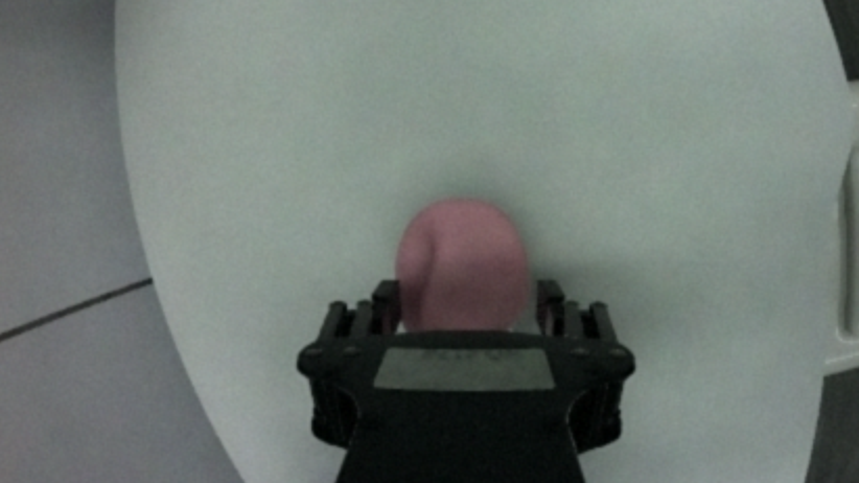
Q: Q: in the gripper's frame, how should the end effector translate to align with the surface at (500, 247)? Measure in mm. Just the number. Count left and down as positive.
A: -13, -23
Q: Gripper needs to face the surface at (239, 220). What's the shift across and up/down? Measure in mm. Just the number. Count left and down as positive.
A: 173, -14
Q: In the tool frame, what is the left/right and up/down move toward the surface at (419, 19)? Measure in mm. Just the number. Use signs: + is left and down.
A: 26, -130
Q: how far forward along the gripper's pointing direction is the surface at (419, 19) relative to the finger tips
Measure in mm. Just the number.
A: 49
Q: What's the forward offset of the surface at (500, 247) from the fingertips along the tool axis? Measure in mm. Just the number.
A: 6
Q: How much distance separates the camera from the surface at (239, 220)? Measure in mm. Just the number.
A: 271
